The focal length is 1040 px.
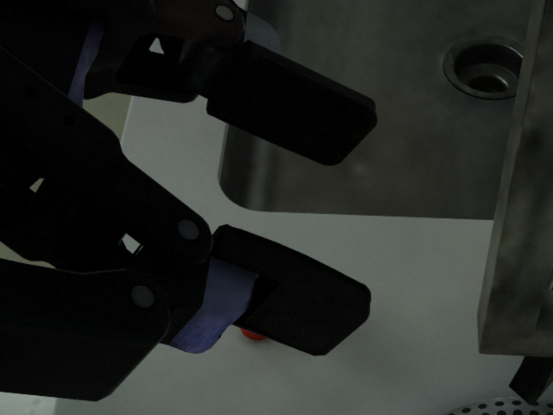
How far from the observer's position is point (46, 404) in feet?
5.925

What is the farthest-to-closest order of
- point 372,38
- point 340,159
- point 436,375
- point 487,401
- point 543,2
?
1. point 372,38
2. point 436,375
3. point 487,401
4. point 340,159
5. point 543,2

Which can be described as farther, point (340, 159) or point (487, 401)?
point (487, 401)

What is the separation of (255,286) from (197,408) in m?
0.628

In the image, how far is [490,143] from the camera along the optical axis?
1.180 meters

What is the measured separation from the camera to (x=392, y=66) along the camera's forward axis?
1.270 metres

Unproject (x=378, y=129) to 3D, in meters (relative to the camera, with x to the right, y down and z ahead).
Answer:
(0.118, -0.090, 1.200)

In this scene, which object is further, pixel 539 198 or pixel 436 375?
pixel 436 375

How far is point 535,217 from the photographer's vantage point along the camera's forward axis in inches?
8.28

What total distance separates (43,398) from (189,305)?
1695 millimetres

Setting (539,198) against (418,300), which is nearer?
(539,198)

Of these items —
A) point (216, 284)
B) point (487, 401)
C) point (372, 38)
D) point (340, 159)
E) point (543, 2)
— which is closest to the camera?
point (543, 2)

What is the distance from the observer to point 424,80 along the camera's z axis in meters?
1.255

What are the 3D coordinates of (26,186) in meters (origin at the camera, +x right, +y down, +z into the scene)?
(-0.049, -0.004, 0.205)

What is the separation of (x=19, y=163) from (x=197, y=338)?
0.158 ft

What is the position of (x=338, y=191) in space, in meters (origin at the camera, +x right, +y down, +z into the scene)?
(0.068, -0.018, 1.141)

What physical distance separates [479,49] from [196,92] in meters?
1.104

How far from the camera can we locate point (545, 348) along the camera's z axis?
248 mm

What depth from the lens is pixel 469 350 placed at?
84.7 centimetres

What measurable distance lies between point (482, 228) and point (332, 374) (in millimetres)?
202

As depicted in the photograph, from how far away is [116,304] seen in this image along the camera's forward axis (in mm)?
180

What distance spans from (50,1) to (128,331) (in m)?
0.076

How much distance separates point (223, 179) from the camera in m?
1.009
